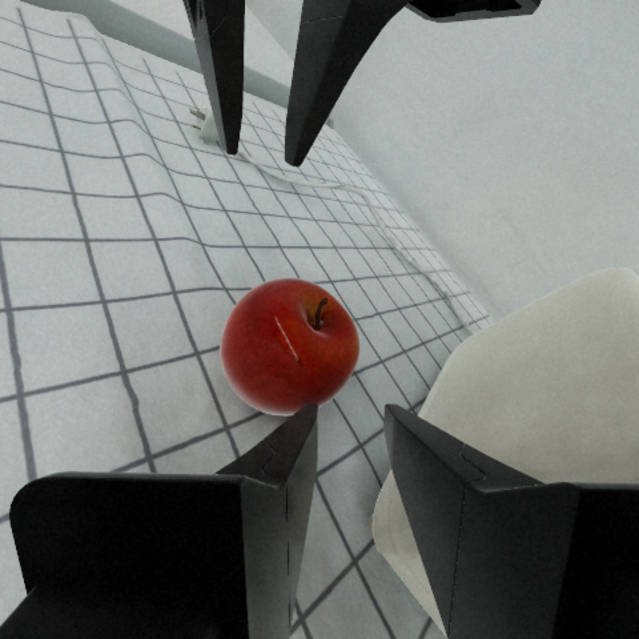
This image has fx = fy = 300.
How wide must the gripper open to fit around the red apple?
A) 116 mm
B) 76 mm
B
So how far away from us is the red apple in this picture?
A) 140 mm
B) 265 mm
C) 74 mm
A
